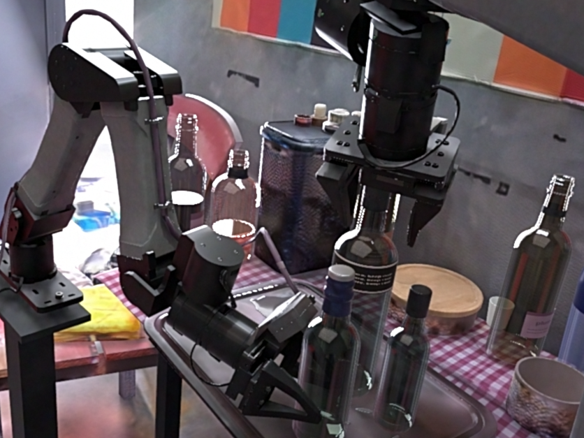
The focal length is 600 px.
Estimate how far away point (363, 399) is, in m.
0.753
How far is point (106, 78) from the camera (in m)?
0.624
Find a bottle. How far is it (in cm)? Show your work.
Position in the image: (335, 374)
Edge pixels: (300, 358), (356, 367)
Size in the image = √((356 − 300)² + (367 − 358)²) = 57 px
Physical size ≈ 5.9 cm
Depth = focal length × physical size / size in the image = 600 × 5.9 / 57 = 62.1 cm
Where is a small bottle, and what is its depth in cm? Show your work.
Position in the image: (415, 348)
Edge pixels: (381, 368), (423, 378)
Size in the image = √((423 − 381)² + (378 − 368)²) = 43 px
Physical size ≈ 4.8 cm
Depth = focal length × physical size / size in the image = 600 × 4.8 / 43 = 67.0 cm
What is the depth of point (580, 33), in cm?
30.4
